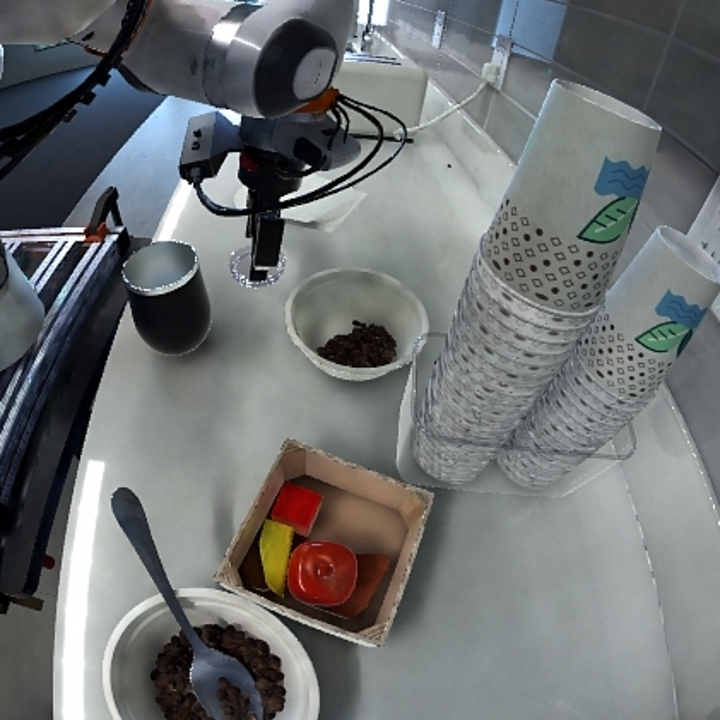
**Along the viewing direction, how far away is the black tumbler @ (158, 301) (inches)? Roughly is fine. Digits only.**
14

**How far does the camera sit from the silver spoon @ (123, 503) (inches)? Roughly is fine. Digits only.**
10

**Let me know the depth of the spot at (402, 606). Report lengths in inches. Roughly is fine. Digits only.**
12

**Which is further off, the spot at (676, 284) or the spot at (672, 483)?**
spot at (672, 483)

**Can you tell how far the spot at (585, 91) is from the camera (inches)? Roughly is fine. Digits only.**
7

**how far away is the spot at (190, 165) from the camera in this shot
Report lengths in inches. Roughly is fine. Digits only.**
13

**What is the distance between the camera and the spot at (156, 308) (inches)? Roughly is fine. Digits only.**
14

